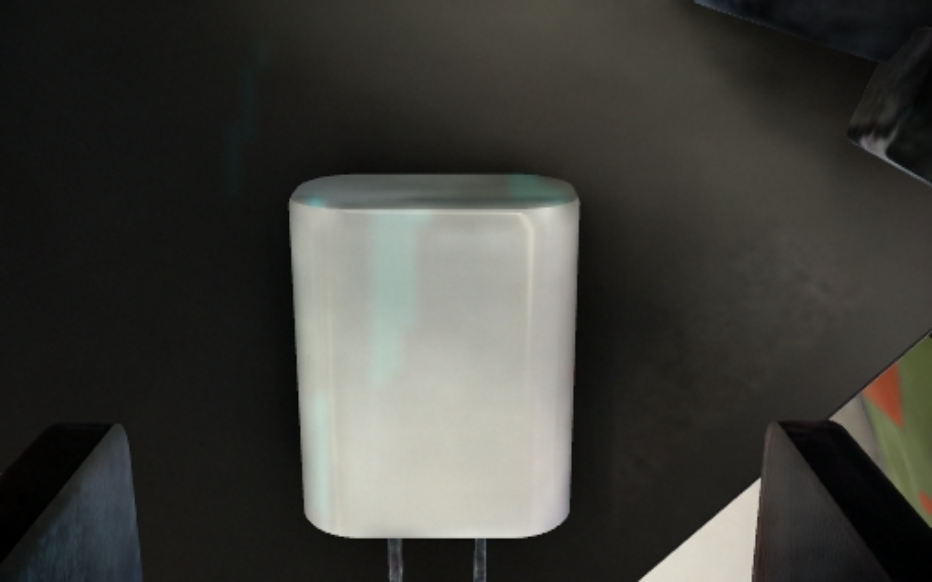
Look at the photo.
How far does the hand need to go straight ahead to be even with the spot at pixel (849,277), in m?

The gripper's remaining advance to be level with the spot at pixel (849,277) is 0.053 metres.

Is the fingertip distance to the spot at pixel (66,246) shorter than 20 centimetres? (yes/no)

Yes

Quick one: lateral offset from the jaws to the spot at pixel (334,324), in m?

Measured sideways from the fingers, the position of the spot at pixel (334,324) is 0.015 metres left.

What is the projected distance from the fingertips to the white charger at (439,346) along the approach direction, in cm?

The remaining forward travel before the fingers are even with the white charger at (439,346) is 2.9 centimetres.

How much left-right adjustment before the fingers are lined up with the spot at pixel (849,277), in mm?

The TCP must translate sideways to align with the spot at pixel (849,277), by 61 millimetres right.

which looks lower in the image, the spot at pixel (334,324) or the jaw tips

The jaw tips are lower in the image.

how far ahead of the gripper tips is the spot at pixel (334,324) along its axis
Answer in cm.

Ignoring sideways offset, the spot at pixel (334,324) is ahead of the fingertips along the gripper's pointing direction by 3.0 centimetres.

